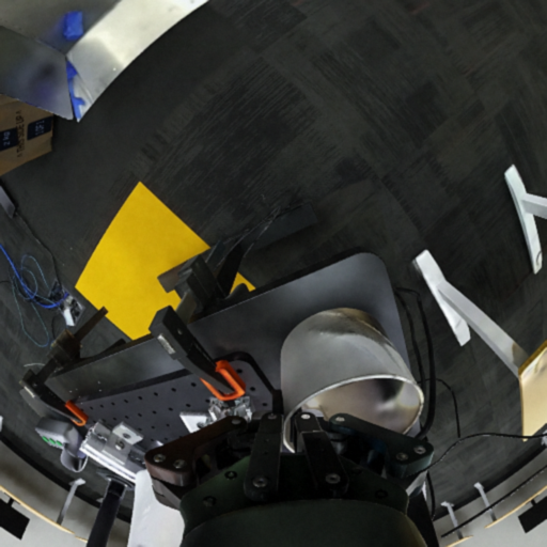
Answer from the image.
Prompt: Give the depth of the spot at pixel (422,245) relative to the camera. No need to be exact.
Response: 97 cm

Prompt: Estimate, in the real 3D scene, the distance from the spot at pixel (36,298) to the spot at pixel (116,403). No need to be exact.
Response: 130 cm

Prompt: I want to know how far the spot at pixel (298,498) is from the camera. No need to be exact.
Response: 7 cm

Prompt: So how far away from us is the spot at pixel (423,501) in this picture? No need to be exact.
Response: 23 cm

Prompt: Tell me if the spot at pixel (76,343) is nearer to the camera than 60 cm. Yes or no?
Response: yes

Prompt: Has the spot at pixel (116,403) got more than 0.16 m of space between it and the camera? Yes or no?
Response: yes

